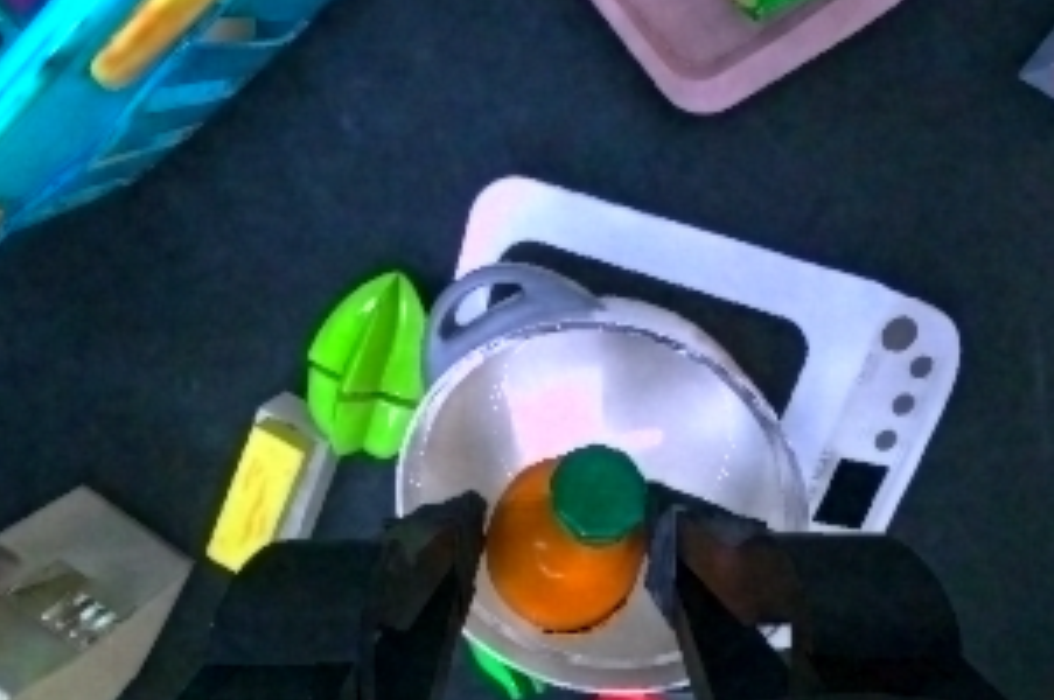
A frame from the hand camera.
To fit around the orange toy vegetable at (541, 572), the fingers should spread 3.4cm.
